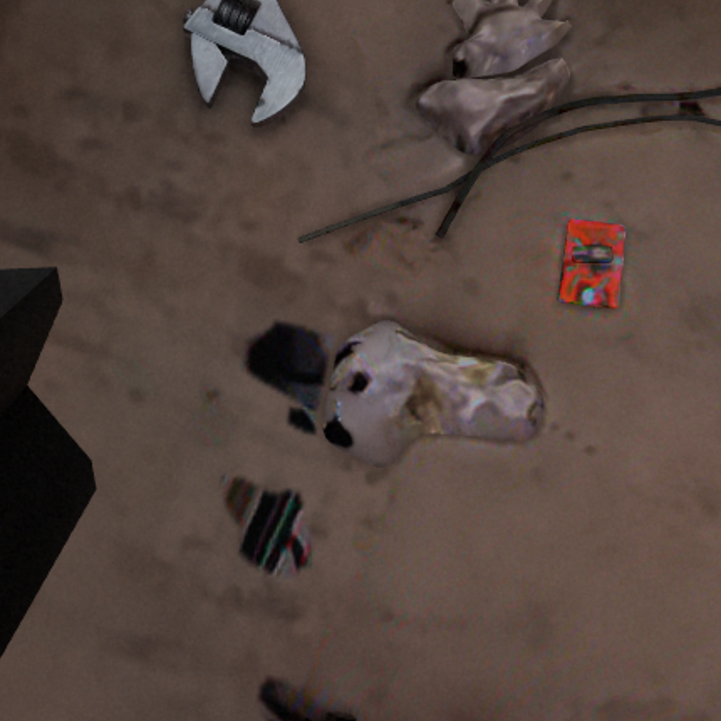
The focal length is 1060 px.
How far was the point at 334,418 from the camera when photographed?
2.582 feet

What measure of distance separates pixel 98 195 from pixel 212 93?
115 millimetres

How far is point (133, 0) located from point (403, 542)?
0.462m

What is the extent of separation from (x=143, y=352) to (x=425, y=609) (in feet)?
0.939

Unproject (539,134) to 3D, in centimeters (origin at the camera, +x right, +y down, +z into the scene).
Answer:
(14.2, -17.9, 84.3)

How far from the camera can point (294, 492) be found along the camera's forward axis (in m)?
0.793

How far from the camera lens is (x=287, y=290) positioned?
811 millimetres

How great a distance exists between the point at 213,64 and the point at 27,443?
75.3 cm

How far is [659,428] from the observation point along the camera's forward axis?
0.823 metres

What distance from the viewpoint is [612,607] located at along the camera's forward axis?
803 mm

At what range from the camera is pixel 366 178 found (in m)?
0.826

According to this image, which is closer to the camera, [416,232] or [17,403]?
[17,403]

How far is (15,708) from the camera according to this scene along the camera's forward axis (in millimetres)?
759

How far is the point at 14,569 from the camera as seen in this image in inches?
3.11

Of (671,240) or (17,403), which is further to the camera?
(671,240)

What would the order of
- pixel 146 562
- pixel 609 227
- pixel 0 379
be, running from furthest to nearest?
1. pixel 609 227
2. pixel 146 562
3. pixel 0 379

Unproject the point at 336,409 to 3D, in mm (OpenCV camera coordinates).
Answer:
(-18, 37, 788)
